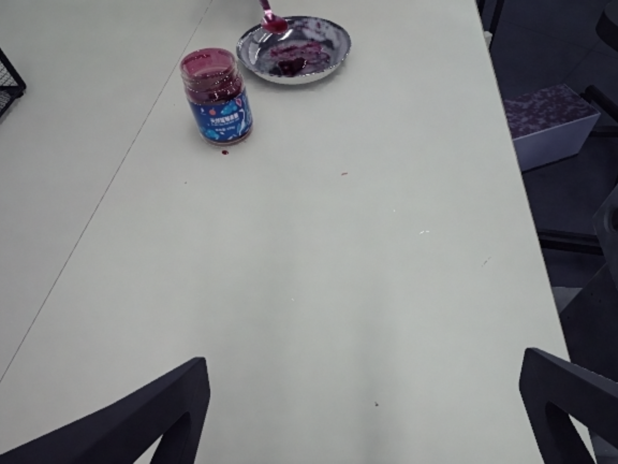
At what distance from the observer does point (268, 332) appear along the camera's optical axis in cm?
31.1

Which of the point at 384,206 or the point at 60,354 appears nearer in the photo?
the point at 60,354

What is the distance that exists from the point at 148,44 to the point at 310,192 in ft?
1.196

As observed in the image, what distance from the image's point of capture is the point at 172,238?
373 mm

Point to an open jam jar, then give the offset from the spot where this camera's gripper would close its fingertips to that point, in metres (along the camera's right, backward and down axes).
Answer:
[229,116], offset (-0.093, -0.293, -0.153)

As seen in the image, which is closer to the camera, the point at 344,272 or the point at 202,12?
the point at 344,272

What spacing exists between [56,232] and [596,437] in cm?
69.5

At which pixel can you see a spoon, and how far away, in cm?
(274, 22), 49.0 cm

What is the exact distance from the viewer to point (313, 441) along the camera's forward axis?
0.263m

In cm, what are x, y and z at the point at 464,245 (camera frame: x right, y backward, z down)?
(13.4, -34.2, 1.2)

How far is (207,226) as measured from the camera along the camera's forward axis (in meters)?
0.379

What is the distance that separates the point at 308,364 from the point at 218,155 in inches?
9.60

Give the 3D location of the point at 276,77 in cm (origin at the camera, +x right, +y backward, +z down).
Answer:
(-3.7, -48.3, -18.1)

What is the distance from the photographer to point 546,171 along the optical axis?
1398 mm

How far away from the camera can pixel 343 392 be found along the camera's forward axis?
280 mm

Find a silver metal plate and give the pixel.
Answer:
(303,44)

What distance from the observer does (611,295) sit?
49.1cm

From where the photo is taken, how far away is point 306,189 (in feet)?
1.300

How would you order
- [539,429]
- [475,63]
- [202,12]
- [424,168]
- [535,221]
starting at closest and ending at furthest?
[539,429] → [424,168] → [475,63] → [202,12] → [535,221]

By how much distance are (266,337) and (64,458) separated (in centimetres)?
24.8
